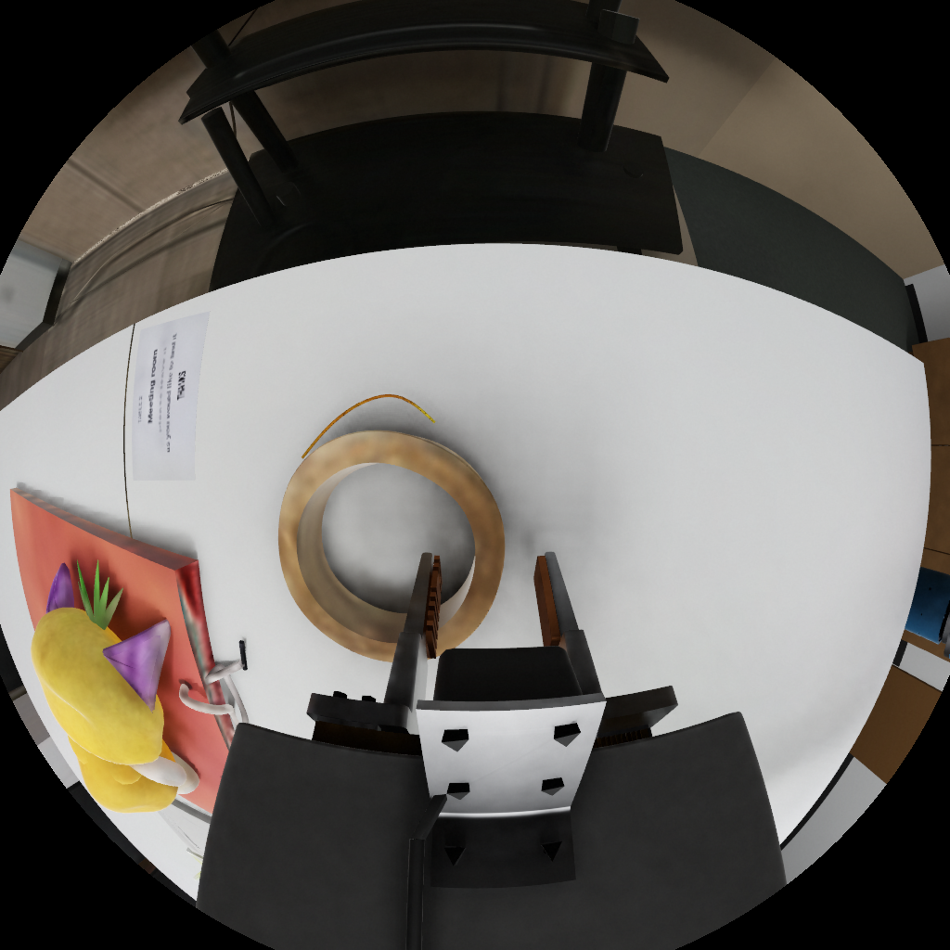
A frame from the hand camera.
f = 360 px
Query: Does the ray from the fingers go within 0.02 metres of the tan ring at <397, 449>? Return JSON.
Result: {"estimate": false}
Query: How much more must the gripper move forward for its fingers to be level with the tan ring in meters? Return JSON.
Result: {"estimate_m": 0.023}
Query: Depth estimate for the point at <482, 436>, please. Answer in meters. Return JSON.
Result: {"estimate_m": 0.160}
